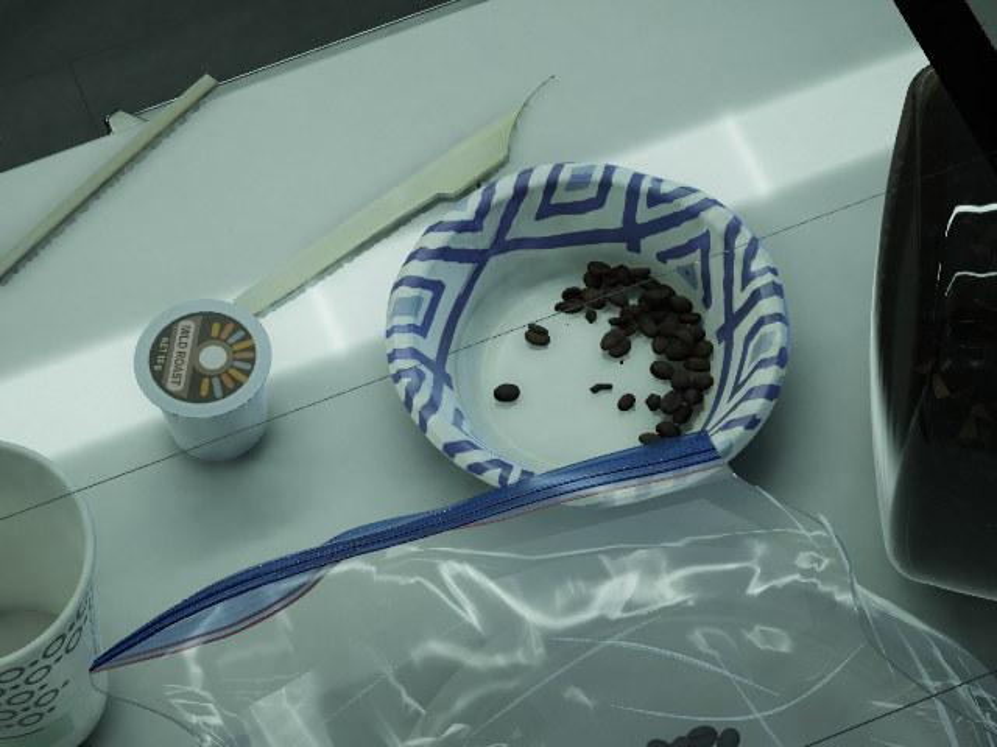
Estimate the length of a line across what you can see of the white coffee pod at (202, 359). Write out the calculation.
Real size ~ 6.2 cm
Edges: (168, 308), (257, 440)
Size in pixels = sqrt((257 - 168)**2 + (440 - 308)**2) = 159 px
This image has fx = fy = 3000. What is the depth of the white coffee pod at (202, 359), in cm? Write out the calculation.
Distance = focal length * real size / size in pixels = 3000 * 6.2 / 159 = 117.0 cm
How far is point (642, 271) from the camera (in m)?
1.166
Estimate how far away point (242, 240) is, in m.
1.196
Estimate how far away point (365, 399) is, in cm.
115.7
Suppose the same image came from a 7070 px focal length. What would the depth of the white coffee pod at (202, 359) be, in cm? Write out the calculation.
Distance = focal length * real size / size in pixels = 7070 * 6.2 / 159 = 275.7 cm
